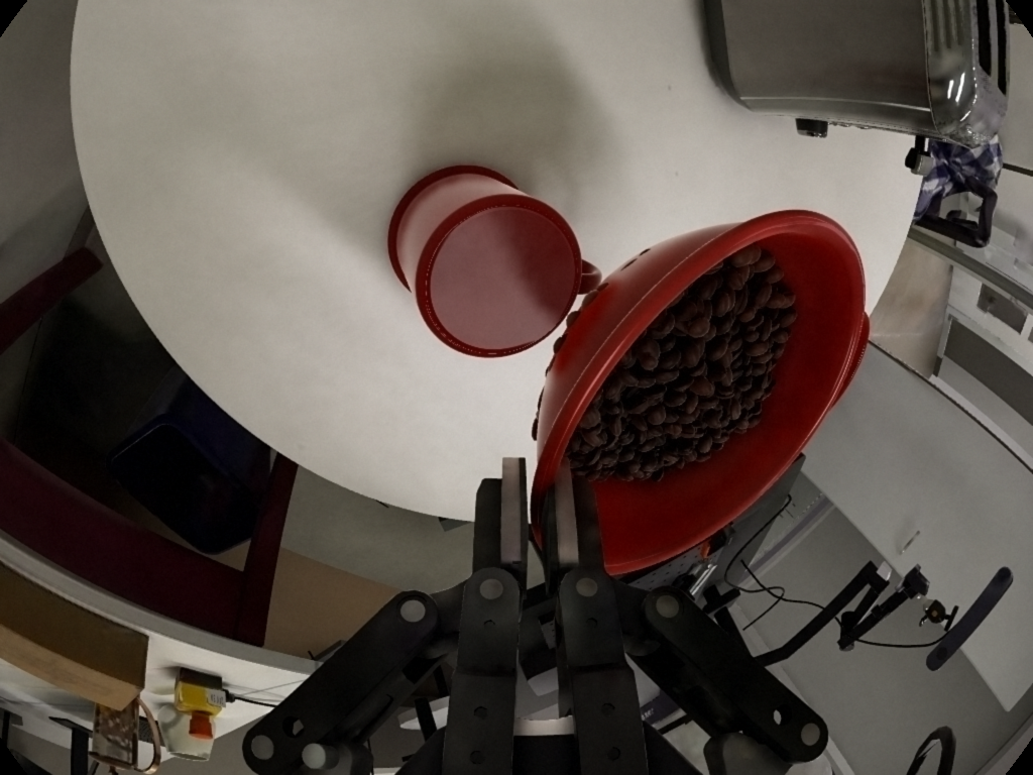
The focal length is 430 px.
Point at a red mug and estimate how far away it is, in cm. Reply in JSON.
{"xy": [465, 261], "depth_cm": 17.6}
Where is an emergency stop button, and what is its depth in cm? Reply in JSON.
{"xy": [202, 689], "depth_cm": 40.4}
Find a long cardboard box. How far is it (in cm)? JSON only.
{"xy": [112, 655], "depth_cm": 28.3}
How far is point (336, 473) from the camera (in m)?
0.315
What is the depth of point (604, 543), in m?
0.174
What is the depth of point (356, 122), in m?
0.190
